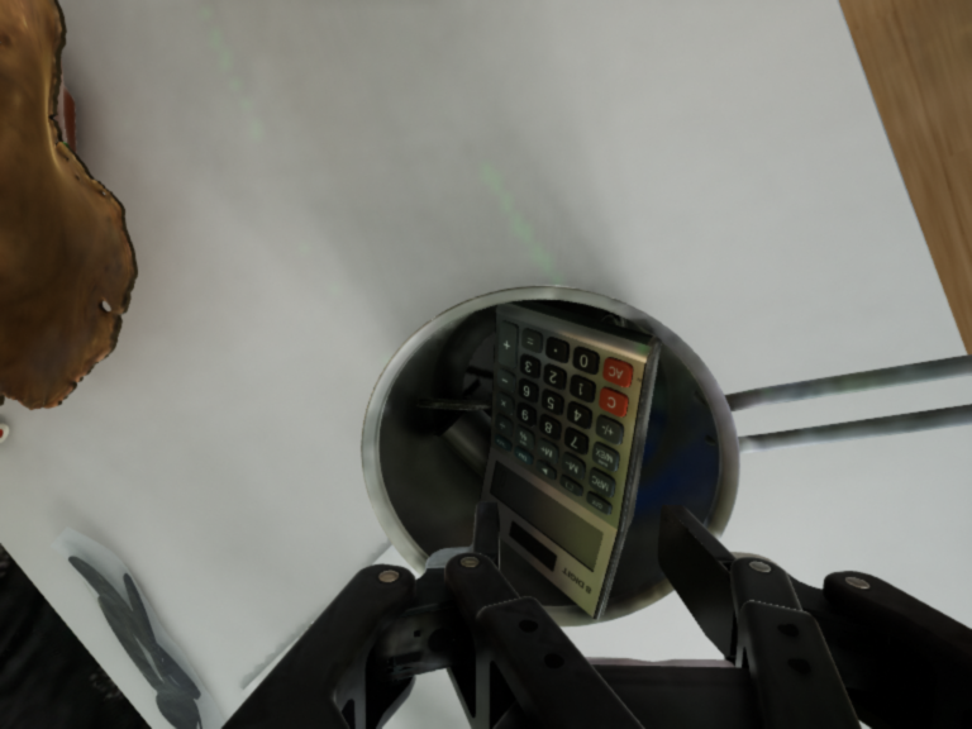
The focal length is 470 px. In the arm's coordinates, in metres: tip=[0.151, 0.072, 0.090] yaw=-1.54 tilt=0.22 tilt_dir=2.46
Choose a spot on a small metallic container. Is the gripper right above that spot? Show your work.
Small metallic container: at (471, 406)
Going straight down, the gripper lands at: (570, 433)
Gap right in the picture ≈ -0.057 m
Gap up in the picture ≈ -0.008 m (as if seen from straight overhead; perspective puts the point's pixel above the landing spot)
Picture right, in the arm's axes = (cos(yaw), sin(yaw)) = (cos(-1.54), sin(-1.54)) = (0.031, -1.000)
Picture up, in the arm's axes = (-sin(yaw), cos(yaw)) = (1.000, 0.031)
Move = gap right * picture right + gap up * picture up = -0.057 * (0.031, -1.000) + (-0.008) * (1.000, 0.031) = (-0.010, 0.057) m
Goal = tip + move = (0.151, 0.072) + (-0.010, 0.057) = (0.141, 0.129) m
Distance to move = sqrt((-0.010)^2 + 0.057^2) = 0.058 m
Lined up (within 0.02 m)? 0.058 >= 0.02, so no
